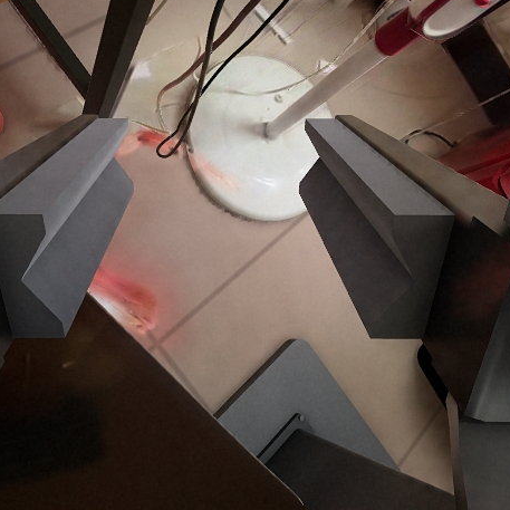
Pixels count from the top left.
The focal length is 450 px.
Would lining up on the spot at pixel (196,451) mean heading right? Nope
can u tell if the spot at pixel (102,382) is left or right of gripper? left
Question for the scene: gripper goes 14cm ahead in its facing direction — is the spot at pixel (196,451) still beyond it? Yep
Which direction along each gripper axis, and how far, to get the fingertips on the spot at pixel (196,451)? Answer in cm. left: 1.7, down: 35.7, forward: 19.4
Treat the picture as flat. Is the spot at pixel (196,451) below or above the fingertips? Below
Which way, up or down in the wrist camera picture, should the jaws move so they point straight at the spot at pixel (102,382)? down
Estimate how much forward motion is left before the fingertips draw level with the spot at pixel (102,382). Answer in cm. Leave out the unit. 20.6
